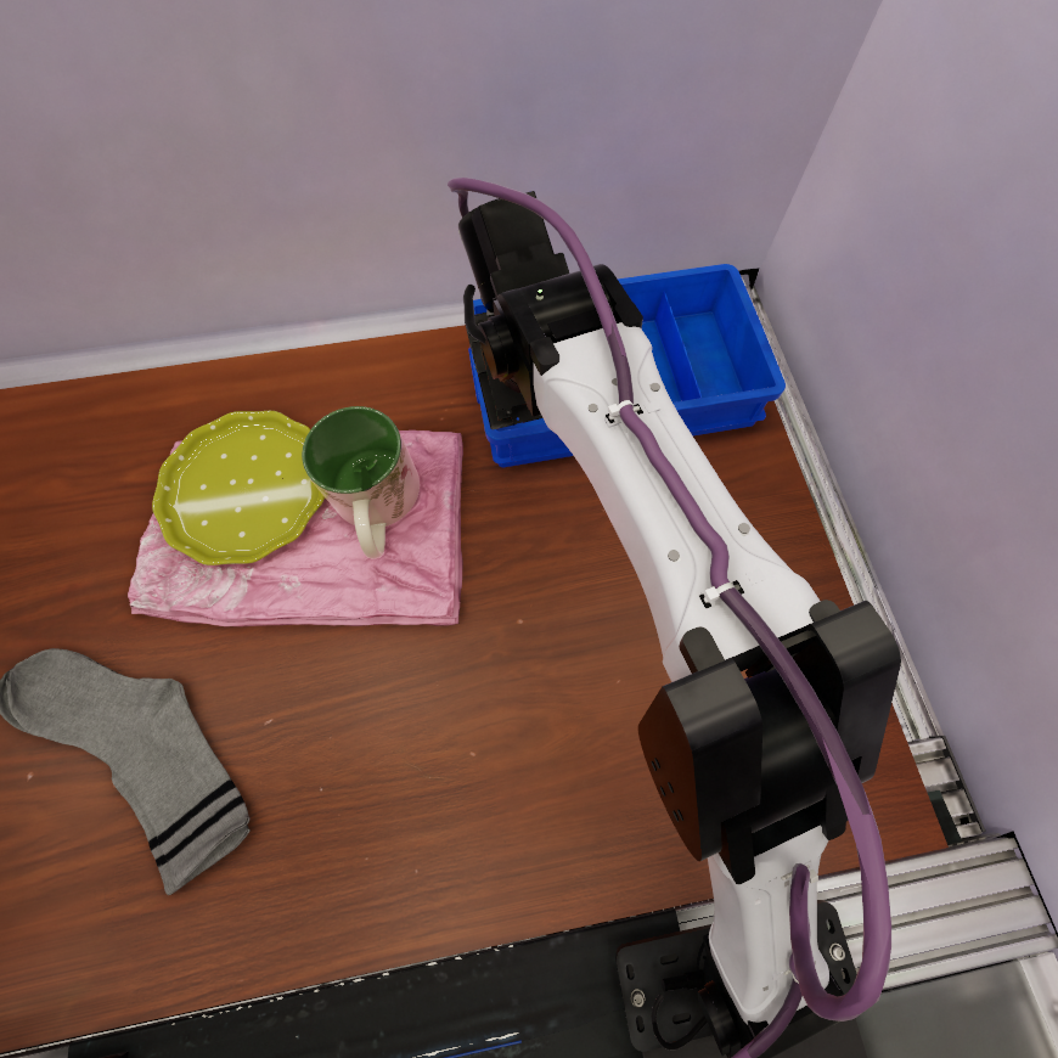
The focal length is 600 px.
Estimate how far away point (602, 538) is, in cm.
70.0
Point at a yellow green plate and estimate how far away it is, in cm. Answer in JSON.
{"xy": [255, 507], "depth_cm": 69.7}
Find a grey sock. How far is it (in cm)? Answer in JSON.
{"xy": [200, 806], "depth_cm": 57.6}
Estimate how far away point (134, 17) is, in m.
0.489
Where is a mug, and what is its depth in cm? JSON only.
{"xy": [321, 452], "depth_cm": 65.8}
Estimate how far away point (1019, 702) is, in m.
0.547
